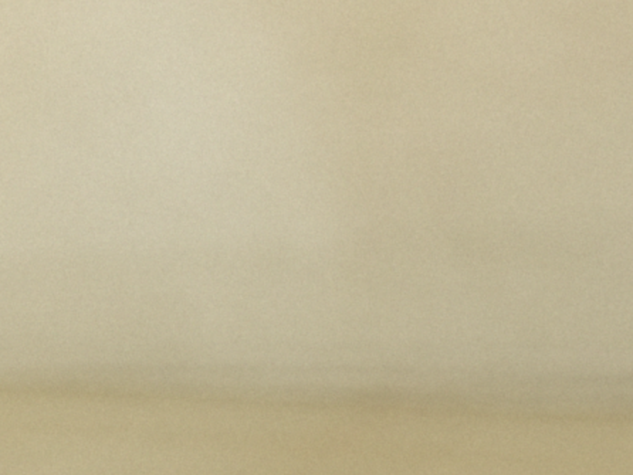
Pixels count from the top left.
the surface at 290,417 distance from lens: 41.4 cm
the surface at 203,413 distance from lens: 43.8 cm
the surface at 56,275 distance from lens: 49.3 cm
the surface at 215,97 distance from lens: 41.5 cm
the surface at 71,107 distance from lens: 45.6 cm
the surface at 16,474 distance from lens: 44.1 cm
